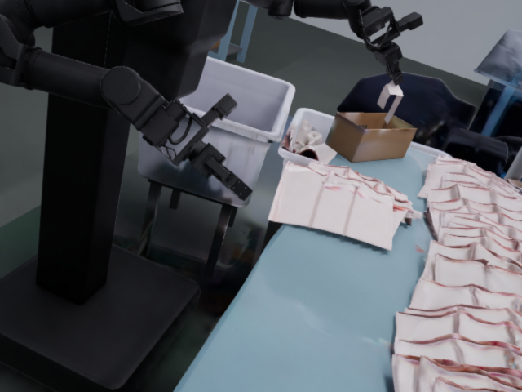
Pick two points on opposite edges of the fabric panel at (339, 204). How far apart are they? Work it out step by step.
Actual span ≈ 29.5 cm
Edges: (276, 189), (393, 218)
Span in pixels = √((393 − 276)² + (218 − 189)²) = 121 px
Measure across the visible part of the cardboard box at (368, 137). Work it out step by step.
Actual span ≈ 30.3 cm
Edges: (327, 137), (413, 137)
Span in pixels = 413 − 327 = 86 px
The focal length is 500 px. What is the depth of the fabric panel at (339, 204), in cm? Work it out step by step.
Depth = focal length × actual span / span in pixels = 500 × 29.5 / 121 = 121.9 cm
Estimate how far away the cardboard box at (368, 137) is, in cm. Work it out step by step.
Depth = focal length × actual span / span in pixels = 500 × 30.3 / 86 = 176.2 cm
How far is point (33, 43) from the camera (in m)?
1.00
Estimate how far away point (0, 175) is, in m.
2.47
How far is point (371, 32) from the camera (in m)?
1.45
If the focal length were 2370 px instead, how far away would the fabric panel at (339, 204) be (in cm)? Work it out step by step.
Depth = focal length × actual span / span in pixels = 2370 × 29.5 / 121 = 577.8 cm
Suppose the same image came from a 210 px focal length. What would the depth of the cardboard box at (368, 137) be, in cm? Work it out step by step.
Depth = focal length × actual span / span in pixels = 210 × 30.3 / 86 = 74.0 cm
